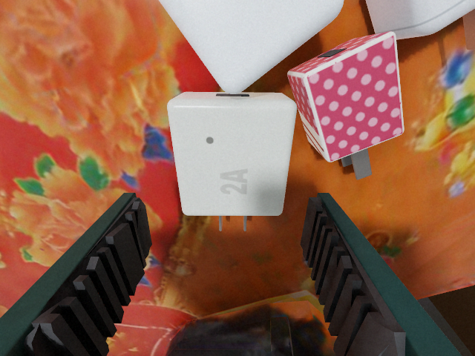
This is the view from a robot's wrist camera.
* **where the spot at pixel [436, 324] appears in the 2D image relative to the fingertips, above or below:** below
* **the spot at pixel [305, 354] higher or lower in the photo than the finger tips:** lower
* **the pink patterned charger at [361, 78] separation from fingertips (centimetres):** 6.5
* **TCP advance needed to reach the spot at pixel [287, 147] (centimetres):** 1.0
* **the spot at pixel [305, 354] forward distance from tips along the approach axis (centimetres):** 0.7
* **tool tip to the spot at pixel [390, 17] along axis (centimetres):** 2.1
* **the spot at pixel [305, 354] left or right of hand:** right
